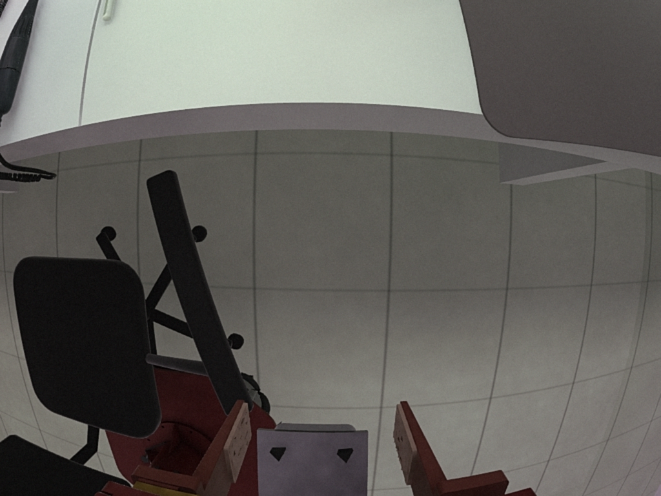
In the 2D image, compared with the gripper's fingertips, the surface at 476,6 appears higher.
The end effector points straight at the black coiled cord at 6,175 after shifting 37 centimeters left and 16 centimeters up.
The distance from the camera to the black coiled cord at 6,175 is 26 centimeters.
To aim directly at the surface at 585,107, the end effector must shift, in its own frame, up.
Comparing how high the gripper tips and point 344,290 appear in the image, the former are lower.
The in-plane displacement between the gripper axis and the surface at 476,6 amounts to 12 centimeters right and 27 centimeters up.
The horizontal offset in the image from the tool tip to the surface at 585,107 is 22 centimeters right.
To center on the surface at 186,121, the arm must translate left.
